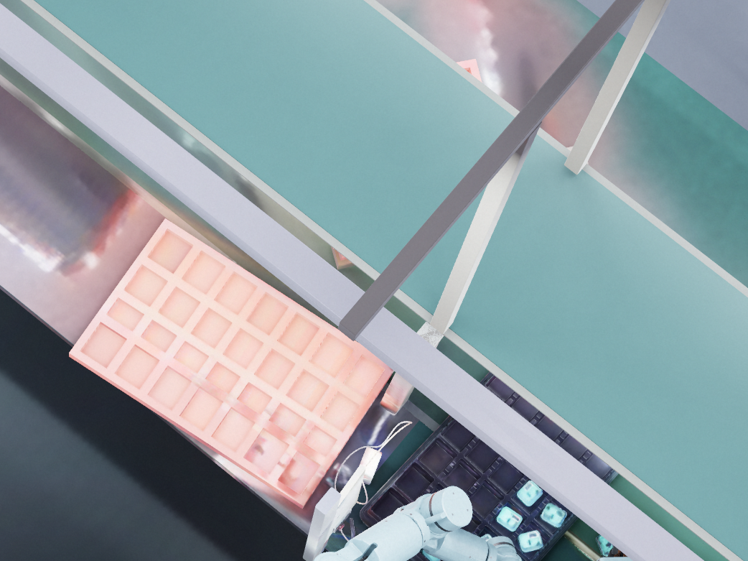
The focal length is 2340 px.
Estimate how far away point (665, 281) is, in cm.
415.1
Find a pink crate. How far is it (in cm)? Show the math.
Position in the image: (173, 358)
Edges: (117, 286), (349, 438)
Size in pixels = √((349 - 117)² + (438 - 286)²) = 277 px
Real size ≈ 53.8 cm
Distance = focal length · real size / size in pixels = 2340 · 53.8 / 277 = 454.5 cm
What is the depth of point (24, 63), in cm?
319.5
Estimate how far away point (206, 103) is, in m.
4.181
